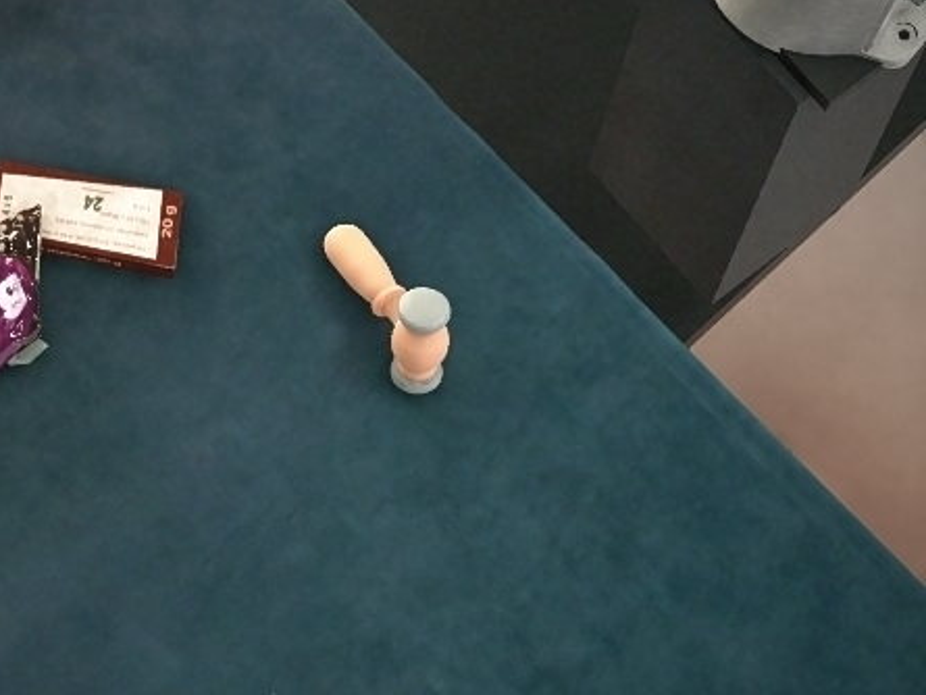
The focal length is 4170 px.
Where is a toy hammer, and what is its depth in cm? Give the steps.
Location: (417, 346)
Edge pixels: (363, 233), (441, 379)
Apparent span = sqrt((441 - 363)^2 + (379 - 233)^2) = 166 px
True span ≈ 10.7 cm
Distance from the camera = focal length * true span / apparent span = 4170 * 10.7 / 166 = 268.8 cm
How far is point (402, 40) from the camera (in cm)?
336.1
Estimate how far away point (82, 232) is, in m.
2.656
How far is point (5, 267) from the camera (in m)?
2.626
